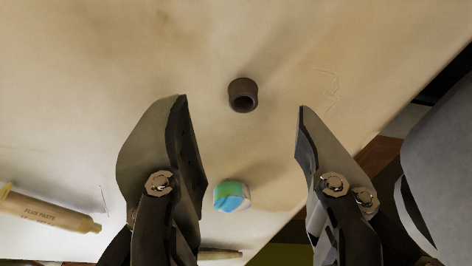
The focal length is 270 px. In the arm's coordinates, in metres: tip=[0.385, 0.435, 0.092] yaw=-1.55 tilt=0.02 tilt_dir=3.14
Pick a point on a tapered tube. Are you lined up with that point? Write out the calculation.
Tapered tube: at (217, 255)
Where the gripper would land: (244, 87)
Offset right in the picture ≈ -0.047 m
Offset up in the picture ≈ -0.254 m
Picture right, in the arm's axes = (cos(yaw), sin(yaw)) = (cos(-1.55), sin(-1.55)) = (0.021, -1.000)
Picture up, in the arm's axes = (-sin(yaw), cos(yaw)) = (1.000, 0.021)
Move = offset right × picture right + offset up × picture up = -0.047 × (0.021, -1.000) + (-0.254) × (1.000, 0.021) = (-0.255, 0.042) m
Goal = tip + move = (0.385, 0.435) + (-0.255, 0.042) = (0.130, 0.477) m
Distance to move = √((-0.255)² + 0.042²) = 0.258 m
Lined up (within 0.02 m)? 0.258 ≥ 0.02, so no
